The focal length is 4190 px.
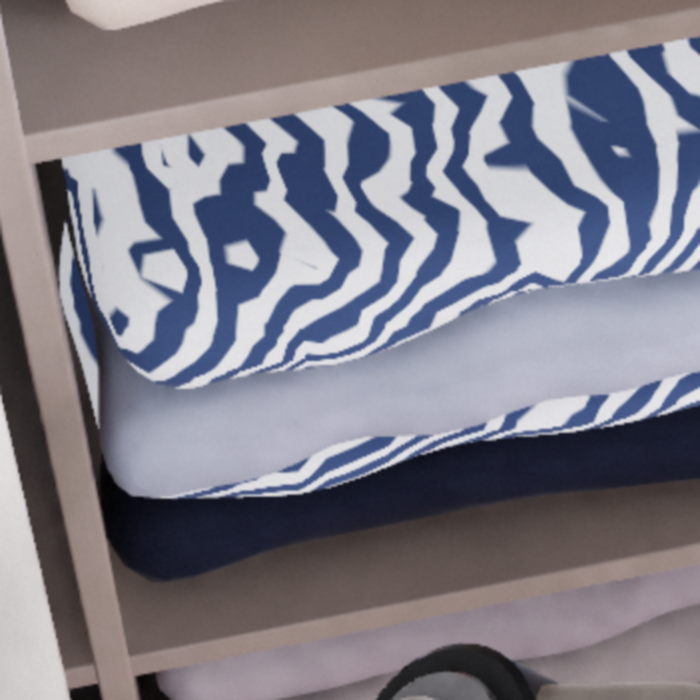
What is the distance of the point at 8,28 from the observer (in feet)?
5.872

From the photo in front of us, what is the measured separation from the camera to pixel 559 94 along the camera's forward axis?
6.616 ft

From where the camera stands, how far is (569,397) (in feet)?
6.770

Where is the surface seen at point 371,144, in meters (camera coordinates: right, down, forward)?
(0.011, -0.099, 2.012)

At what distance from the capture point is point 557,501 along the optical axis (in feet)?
7.121

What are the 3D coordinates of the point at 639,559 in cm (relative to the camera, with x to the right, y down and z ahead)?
(14.8, 10.7, 215.1)

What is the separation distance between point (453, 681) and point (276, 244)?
0.477m

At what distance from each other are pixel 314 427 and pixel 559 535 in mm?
193

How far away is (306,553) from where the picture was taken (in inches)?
85.11

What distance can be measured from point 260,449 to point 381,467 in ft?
0.288

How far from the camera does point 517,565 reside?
7.057ft

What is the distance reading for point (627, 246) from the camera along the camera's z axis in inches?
77.70

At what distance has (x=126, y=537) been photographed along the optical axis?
211.9 centimetres

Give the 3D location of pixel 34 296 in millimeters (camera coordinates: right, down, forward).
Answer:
(-139, -24, 1850)

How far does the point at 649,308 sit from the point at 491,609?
0.277 meters

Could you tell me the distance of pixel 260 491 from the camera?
2.075m
